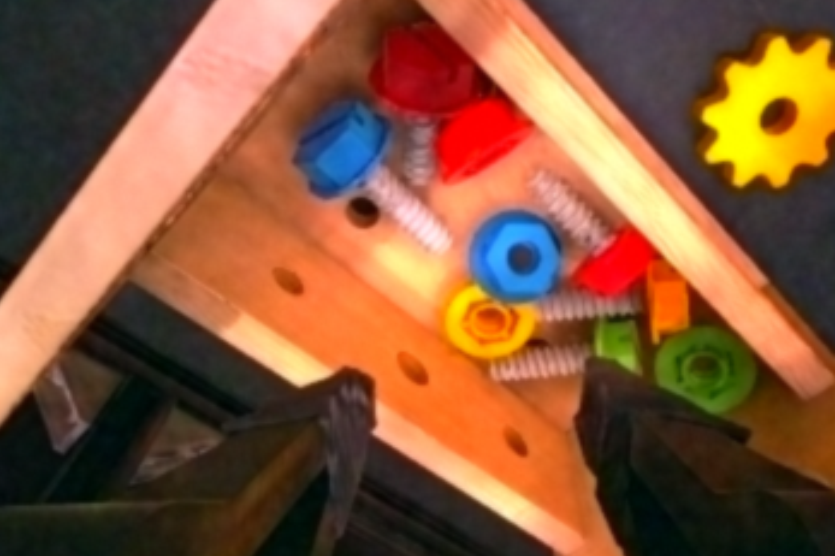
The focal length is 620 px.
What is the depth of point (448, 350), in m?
0.252
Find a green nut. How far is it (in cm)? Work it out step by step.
Position in the image: (708, 391)
Endpoints: (664, 342), (750, 388)
Size in the image = sqrt((750 - 664)^2 + (388 - 342)^2) = 98 px
Actual size: about 3.4 cm
Depth = focal length * actual size / size in the image = 620 * 3.4 / 98 = 21.5 cm
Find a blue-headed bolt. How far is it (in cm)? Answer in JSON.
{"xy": [347, 145], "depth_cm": 18.0}
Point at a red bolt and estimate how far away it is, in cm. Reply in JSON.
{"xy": [419, 58], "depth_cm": 17.0}
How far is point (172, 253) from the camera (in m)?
0.167
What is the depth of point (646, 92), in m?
0.219
